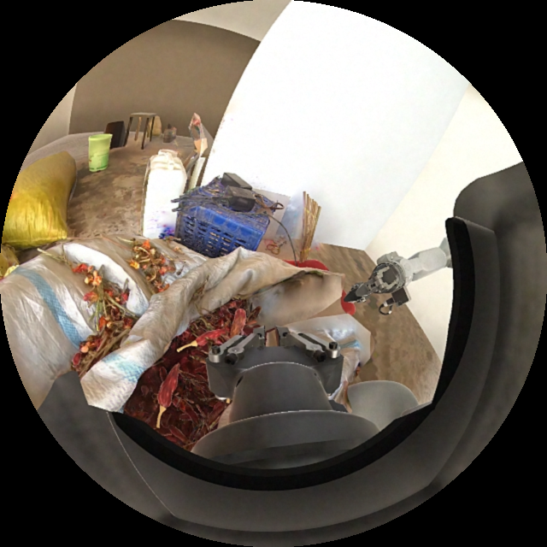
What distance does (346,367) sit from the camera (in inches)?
11.36

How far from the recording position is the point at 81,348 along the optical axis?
0.497ft

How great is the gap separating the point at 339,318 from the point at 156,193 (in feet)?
2.999

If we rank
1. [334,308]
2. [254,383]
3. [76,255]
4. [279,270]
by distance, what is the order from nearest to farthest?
[254,383], [76,255], [279,270], [334,308]

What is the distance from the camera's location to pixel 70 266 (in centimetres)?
17.2

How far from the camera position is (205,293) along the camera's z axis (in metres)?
0.335

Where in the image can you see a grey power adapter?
(247, 198)

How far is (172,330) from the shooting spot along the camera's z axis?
0.228 m

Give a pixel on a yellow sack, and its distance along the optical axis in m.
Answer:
(65, 232), 0.536 m

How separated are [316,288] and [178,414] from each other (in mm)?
412

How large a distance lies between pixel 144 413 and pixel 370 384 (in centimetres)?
68.1

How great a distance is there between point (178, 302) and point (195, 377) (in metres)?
0.136

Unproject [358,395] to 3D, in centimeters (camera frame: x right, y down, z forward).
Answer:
(27.8, 39.8, 48.4)

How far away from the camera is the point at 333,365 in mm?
104

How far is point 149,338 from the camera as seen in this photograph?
0.177m

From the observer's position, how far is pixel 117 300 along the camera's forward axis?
0.730ft

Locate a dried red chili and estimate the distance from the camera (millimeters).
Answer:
(167, 398), 209 millimeters

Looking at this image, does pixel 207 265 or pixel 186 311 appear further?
pixel 207 265

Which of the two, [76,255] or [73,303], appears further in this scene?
[76,255]

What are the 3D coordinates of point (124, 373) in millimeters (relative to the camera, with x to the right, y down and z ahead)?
(-152, 102, 131)
